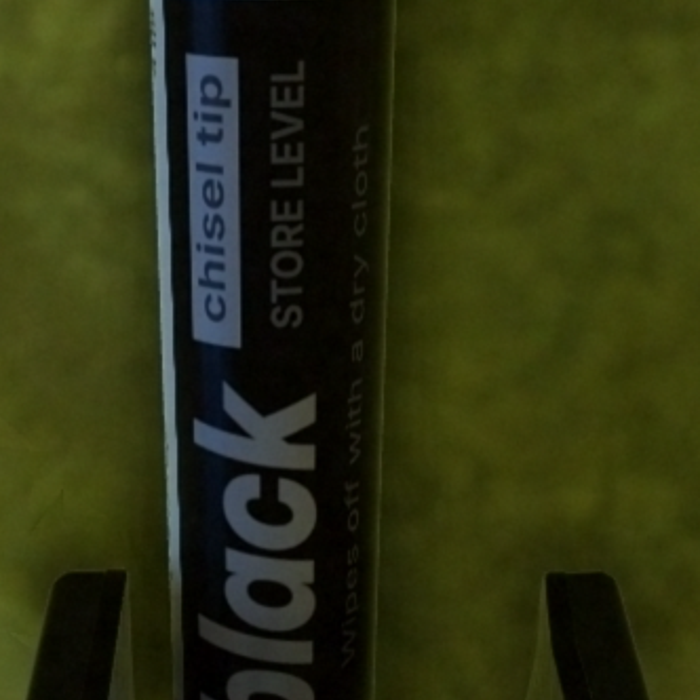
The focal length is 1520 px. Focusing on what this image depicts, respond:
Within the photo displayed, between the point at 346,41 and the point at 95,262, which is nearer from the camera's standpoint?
the point at 346,41

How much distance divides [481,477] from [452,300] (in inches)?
0.68

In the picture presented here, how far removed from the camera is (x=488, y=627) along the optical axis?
14.5 centimetres

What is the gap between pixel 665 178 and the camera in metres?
0.131

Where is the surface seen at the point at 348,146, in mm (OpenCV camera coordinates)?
(0, -15, 109)

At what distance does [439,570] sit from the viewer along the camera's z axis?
0.143 meters

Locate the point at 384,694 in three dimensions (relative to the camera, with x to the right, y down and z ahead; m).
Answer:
(0.003, 0.033, 0.147)

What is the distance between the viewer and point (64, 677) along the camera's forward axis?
114mm

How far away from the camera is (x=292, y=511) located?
0.117 m

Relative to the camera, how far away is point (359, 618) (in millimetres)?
124

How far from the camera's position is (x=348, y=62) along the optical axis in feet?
0.349

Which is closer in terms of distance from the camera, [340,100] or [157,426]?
[340,100]

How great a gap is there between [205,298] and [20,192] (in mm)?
25

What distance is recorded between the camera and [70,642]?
118 millimetres

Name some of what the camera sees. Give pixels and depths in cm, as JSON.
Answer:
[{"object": "black marker", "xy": [277, 22], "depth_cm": 10.3}]
